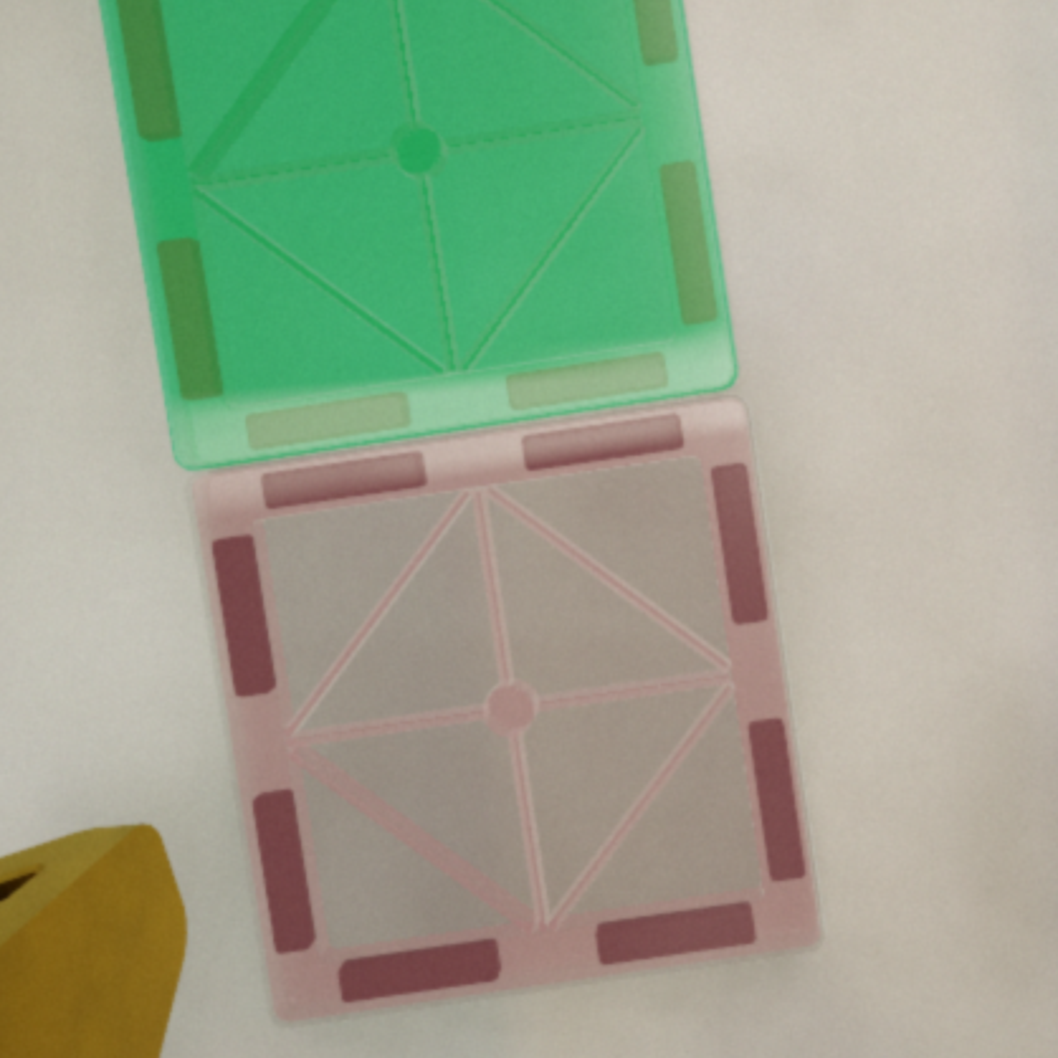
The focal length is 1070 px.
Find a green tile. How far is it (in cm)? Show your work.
Location: (429, 218)
Opposite edges: (129, 188), (698, 101)
Size in pixels = √((698 − 129)² + (188 − 101)²) = 576 px
Real size ≈ 7.4 cm
Distance from the camera = focal length × real size / size in pixels = 1070 × 7.4 / 576 = 13.7 cm
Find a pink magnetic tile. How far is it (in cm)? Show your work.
Location: (588, 758)
Opposite edges: (228, 751), (789, 670)
Size in pixels = √((789 − 228)² + (751 − 670)²) = 567 px
Real size ≈ 7.4 cm
Distance from the camera = focal length × real size / size in pixels = 1070 × 7.4 / 567 = 14.0 cm
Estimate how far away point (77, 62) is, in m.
0.145
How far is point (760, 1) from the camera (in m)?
0.145
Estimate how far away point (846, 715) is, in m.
0.147
